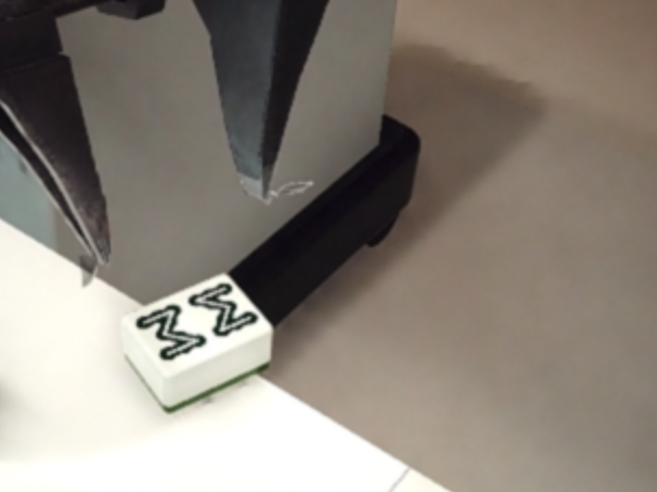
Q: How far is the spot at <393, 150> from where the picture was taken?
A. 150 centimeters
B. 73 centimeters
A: A
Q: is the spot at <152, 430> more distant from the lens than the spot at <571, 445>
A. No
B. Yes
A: A
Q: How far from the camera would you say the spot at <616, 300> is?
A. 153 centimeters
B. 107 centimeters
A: A
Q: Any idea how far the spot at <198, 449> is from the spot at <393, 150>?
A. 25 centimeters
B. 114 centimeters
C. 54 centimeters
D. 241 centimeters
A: B
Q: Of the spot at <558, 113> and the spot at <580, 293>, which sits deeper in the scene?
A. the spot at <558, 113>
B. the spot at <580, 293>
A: A
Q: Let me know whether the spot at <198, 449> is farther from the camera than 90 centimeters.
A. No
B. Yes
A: A
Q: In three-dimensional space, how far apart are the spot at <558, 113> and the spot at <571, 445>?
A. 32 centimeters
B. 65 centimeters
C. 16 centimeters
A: B
